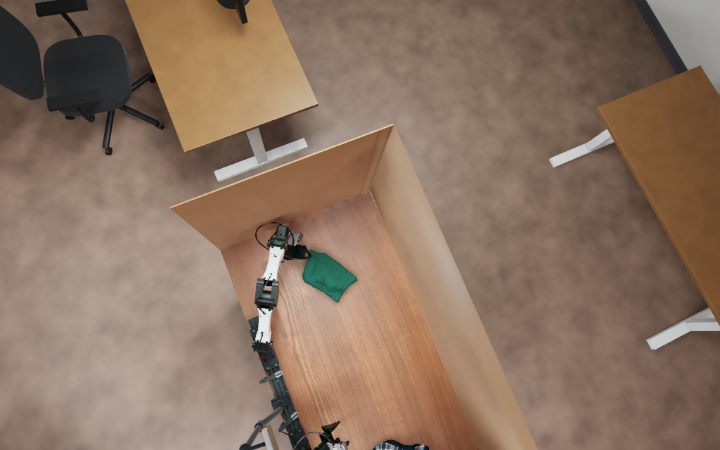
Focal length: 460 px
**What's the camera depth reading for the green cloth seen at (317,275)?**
2.26 m.

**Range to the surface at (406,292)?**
2.34 m.

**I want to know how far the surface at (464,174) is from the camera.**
3.31 m.

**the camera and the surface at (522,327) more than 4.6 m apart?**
No.

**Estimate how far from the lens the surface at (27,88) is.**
2.45 m.

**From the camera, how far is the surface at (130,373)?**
2.82 m.

